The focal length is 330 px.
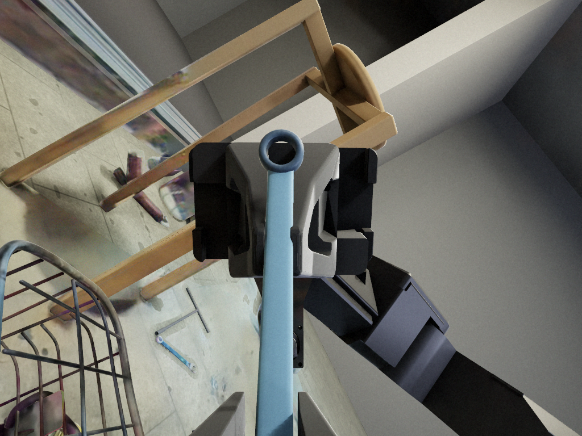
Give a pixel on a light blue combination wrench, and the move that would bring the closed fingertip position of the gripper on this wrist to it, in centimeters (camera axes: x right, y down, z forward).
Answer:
(275, 323), offset (0.2, -3.1, -1.3)

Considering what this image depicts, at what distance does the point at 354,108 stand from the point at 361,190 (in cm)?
47.5

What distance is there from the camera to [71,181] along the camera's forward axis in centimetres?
82.6

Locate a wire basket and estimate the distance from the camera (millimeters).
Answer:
[49, 415], 342 millimeters

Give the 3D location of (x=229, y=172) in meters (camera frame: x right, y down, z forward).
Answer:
(-0.028, -0.021, 0.150)

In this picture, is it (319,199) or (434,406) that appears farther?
(434,406)

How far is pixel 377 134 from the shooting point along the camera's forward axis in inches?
21.56

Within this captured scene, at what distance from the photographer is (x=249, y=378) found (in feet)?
4.04

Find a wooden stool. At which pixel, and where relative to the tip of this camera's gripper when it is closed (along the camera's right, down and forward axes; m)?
(363, 103), offset (0.141, -0.273, 0.512)

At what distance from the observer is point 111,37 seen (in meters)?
1.31

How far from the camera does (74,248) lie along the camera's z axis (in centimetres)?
71.4

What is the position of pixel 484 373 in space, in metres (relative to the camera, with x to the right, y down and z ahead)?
(0.245, 0.197, 0.417)

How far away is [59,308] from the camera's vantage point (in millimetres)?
576

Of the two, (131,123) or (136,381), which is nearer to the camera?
(136,381)

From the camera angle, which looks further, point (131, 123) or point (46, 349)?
point (131, 123)

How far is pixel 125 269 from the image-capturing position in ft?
1.86

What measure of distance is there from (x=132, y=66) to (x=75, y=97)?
359 millimetres

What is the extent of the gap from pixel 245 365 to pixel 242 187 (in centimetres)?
127.8

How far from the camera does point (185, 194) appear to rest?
1295 millimetres

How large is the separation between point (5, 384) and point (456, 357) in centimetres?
61.8
